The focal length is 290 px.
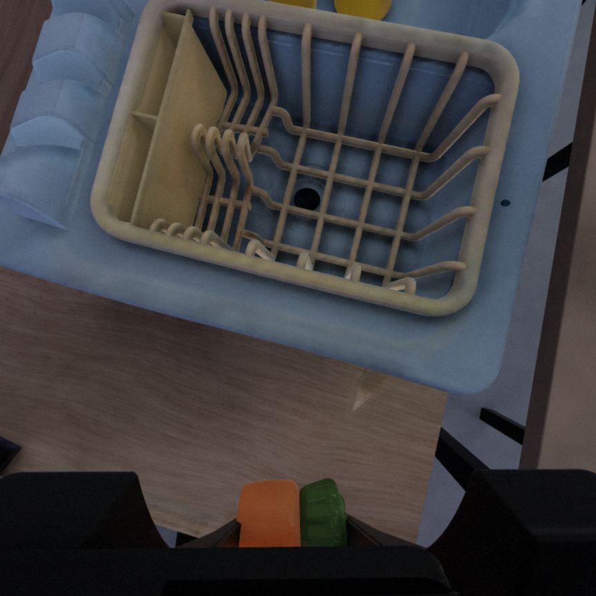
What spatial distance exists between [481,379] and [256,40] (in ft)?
0.661

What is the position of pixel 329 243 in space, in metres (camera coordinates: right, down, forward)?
(0.021, -0.037, 0.196)

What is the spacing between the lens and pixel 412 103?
16.7 cm

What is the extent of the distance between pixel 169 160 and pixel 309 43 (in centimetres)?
9.0

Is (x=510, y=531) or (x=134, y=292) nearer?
(x=510, y=531)

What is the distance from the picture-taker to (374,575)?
0.029 m

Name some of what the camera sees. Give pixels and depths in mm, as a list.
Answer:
- yellow dish rack (177, 131): 154 mm

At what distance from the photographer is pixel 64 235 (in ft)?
0.489

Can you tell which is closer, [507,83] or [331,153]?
[507,83]

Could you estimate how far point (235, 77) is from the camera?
0.177 meters

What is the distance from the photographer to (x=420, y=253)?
0.190 metres

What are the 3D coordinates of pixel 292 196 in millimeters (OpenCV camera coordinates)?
(-4, -70, 202)

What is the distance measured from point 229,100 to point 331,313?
5.80 inches

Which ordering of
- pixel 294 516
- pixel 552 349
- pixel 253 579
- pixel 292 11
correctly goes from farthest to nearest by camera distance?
pixel 552 349, pixel 292 11, pixel 294 516, pixel 253 579

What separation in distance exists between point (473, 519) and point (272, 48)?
20.3 cm

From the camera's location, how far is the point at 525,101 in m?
0.141

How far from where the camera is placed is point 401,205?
188 mm

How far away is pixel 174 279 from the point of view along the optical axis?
14.4cm
